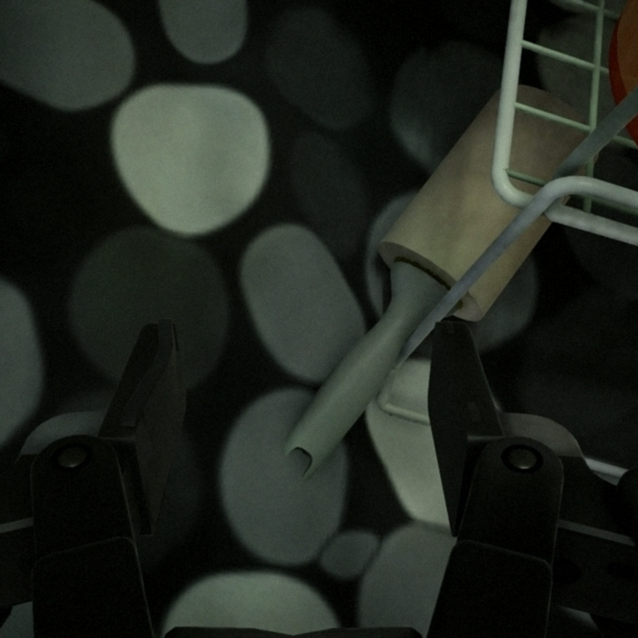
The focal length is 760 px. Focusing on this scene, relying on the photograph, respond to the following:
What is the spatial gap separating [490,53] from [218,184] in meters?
0.190

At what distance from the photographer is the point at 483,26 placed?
0.451 meters

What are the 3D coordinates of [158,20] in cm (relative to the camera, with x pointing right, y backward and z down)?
(-8.5, -40.3, -15.9)

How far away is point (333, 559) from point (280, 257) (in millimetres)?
143

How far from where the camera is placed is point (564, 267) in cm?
41.0

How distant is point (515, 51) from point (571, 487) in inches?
7.68

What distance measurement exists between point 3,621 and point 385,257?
0.951ft

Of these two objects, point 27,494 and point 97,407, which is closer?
point 27,494

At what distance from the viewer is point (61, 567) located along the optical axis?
0.086 m

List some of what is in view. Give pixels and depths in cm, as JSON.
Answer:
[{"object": "wire shelf", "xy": [604, 133], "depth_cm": 21.2}, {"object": "white wire rack", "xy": [505, 117], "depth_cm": 25.3}]

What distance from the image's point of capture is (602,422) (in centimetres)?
42.9

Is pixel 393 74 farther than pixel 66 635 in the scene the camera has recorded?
Yes

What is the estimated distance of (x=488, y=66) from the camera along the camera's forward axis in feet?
1.440

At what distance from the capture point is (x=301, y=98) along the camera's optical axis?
0.395 metres

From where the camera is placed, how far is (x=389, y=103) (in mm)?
416

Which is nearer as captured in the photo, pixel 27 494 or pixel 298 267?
pixel 27 494

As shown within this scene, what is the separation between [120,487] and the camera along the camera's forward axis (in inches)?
4.11

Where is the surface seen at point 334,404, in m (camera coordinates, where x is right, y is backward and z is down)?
(0.007, -0.351, 0.039)
